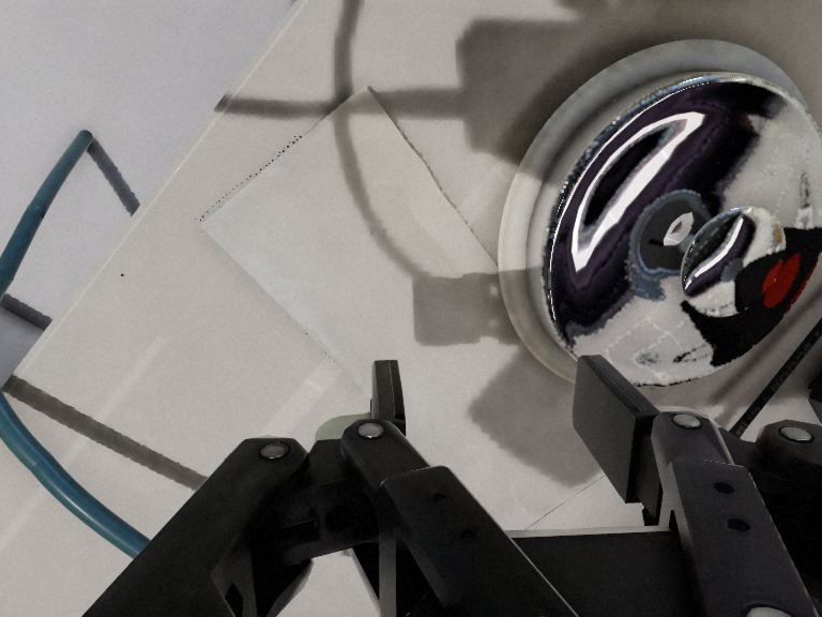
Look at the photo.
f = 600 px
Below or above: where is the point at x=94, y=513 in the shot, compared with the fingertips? The point at x=94, y=513 appears below the fingertips in the shot.
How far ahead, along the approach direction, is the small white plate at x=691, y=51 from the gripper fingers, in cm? 8.8 centimetres forward.
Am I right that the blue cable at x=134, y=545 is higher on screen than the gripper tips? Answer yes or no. No.
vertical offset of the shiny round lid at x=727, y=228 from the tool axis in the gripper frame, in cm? It's 3.5 centimetres up in the gripper's frame.
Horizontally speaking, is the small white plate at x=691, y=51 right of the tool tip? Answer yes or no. Yes
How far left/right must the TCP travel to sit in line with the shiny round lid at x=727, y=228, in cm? Around 9.4 centimetres to the right.
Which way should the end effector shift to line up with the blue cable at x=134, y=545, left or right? Left, no doubt.
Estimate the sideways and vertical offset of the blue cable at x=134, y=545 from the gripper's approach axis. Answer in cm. Move the gripper 11.9 centimetres to the left and 7.8 centimetres down.
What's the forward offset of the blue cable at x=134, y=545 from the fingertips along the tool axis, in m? About 0.037 metres along the axis.
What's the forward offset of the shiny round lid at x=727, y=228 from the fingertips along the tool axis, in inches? That'd be 2.1 inches.
